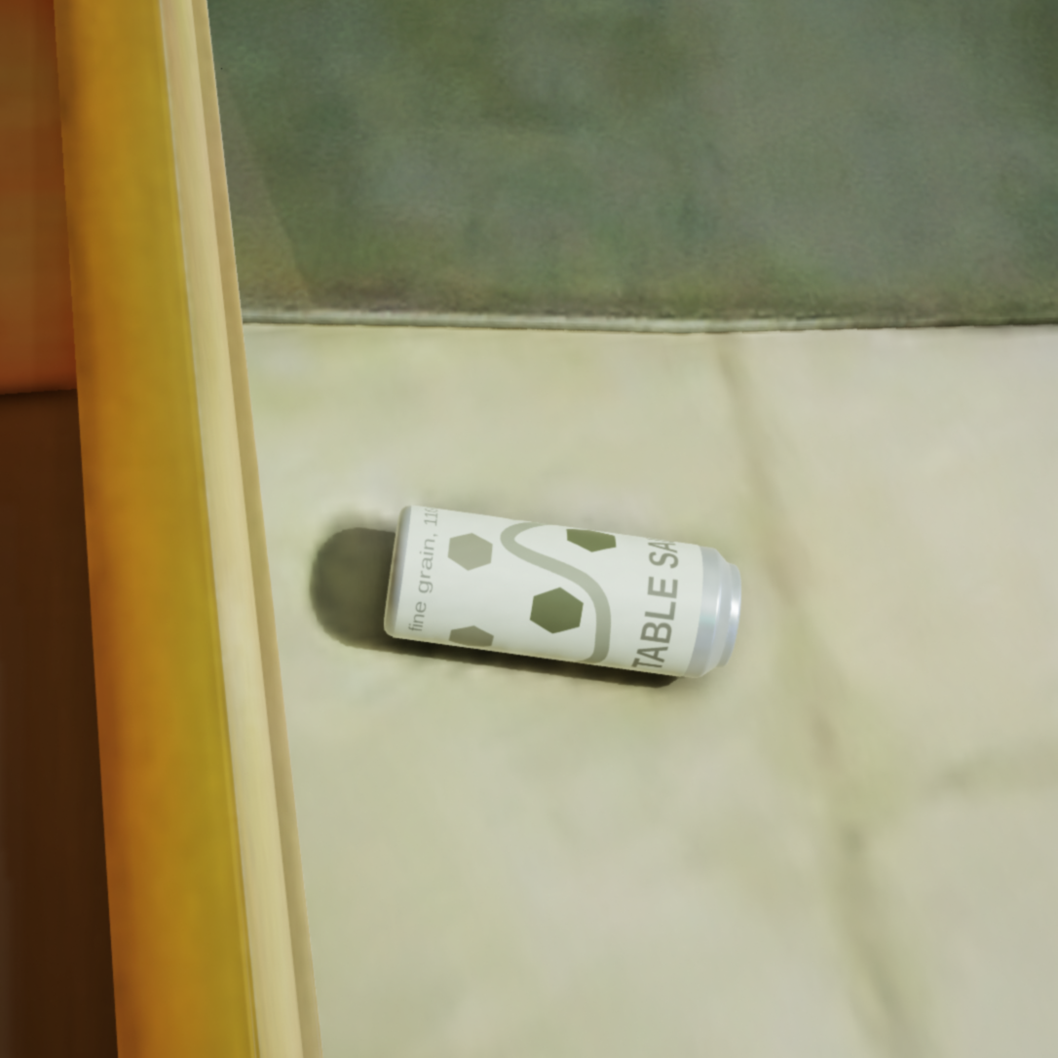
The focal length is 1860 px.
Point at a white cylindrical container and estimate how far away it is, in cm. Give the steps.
Position in the image: (501, 583)
Endpoints: (390, 569), (739, 618)
Apparent size = sqrt((739 - 390)^2 + (618 - 569)^2) = 352 px
Physical size: about 9.7 cm
Depth = focal length * physical size / apparent size = 1860 * 9.7 / 352 = 51.3 cm
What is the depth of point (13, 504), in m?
0.350
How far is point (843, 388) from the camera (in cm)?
59.1
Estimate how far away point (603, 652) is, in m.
0.514
